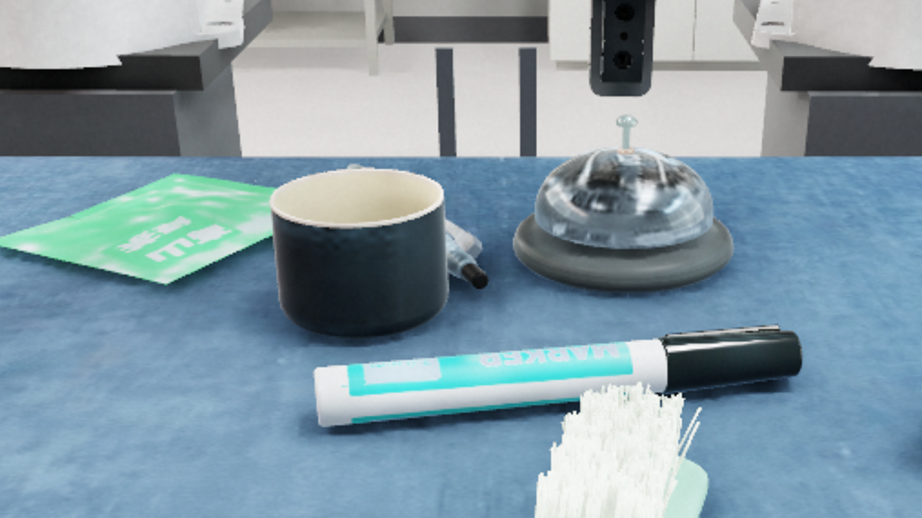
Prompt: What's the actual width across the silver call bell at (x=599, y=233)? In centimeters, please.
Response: 6.5

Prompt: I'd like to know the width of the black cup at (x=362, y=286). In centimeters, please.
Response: 5.6

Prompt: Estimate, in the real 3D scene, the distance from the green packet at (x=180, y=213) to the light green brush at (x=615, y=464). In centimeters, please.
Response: 27.5

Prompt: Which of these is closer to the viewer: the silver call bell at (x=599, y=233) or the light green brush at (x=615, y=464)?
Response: light green brush

